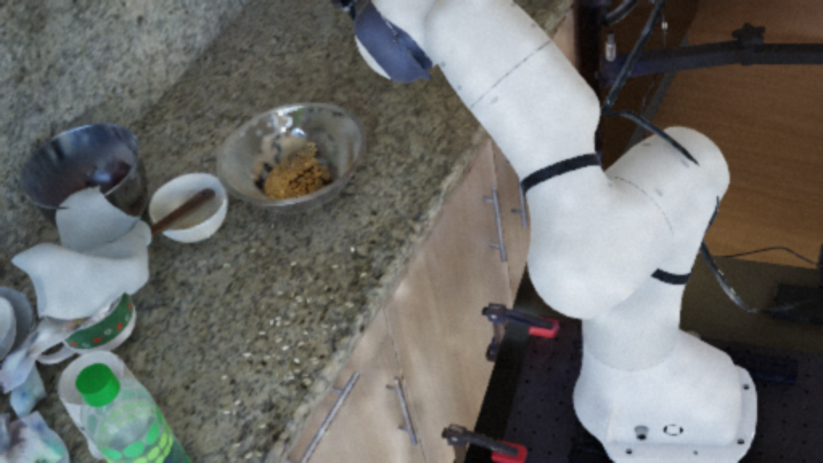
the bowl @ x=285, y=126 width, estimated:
0.24 m
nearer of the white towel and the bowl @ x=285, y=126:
the white towel
